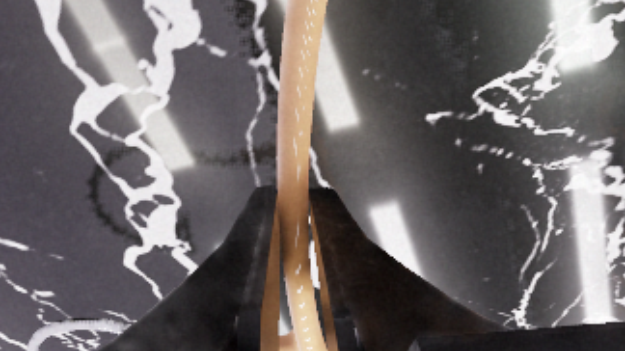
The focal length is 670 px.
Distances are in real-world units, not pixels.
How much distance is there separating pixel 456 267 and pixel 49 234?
123 mm

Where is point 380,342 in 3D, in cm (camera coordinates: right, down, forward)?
(0.7, 1.8, 7.2)

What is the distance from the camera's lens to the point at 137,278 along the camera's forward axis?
8.43 inches

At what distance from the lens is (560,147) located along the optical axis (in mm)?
180

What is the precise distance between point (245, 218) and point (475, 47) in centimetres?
7.4

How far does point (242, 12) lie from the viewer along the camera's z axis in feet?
0.502

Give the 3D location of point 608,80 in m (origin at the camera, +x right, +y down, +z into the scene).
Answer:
(0.074, -0.024, 0.166)

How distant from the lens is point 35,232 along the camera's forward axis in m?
0.200

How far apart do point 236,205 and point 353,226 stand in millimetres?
83

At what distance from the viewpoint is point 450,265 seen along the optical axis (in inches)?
8.31

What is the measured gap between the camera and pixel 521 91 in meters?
0.168

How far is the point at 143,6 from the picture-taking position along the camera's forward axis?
0.498ft

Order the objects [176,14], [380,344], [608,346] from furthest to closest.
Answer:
[176,14] > [380,344] > [608,346]

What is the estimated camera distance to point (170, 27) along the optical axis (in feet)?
0.510

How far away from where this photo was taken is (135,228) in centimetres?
19.9

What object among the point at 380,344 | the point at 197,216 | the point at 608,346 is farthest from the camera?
the point at 197,216

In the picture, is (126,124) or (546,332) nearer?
(546,332)

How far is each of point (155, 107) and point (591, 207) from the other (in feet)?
0.412

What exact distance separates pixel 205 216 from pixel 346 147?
4.8cm

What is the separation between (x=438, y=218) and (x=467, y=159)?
0.077 feet

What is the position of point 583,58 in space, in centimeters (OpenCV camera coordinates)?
(6.6, -2.8, 16.2)

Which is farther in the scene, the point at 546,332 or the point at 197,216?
the point at 197,216
